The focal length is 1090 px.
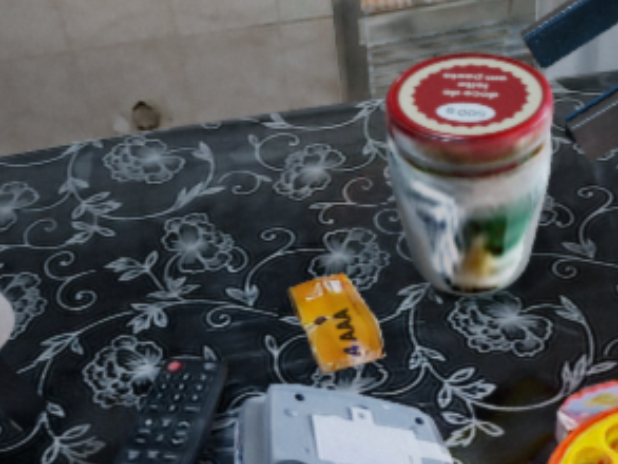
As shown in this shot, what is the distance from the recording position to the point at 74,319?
0.746m

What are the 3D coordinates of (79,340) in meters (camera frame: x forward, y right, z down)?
(0.729, -0.150, 0.072)

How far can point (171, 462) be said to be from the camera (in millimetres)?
608

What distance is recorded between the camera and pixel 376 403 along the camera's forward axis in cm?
59.3

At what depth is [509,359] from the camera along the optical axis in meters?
0.673

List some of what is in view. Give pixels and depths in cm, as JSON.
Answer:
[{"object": "jar", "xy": [484, 230], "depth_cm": 67.1}]

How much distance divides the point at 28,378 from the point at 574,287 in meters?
0.360

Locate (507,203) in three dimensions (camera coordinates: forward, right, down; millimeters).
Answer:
(660, 121, -17)

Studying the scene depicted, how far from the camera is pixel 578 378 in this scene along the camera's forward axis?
65.4cm

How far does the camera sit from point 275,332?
71.6 cm

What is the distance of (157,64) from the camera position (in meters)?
2.069

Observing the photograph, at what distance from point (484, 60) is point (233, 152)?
258 millimetres

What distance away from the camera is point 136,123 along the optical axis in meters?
2.136
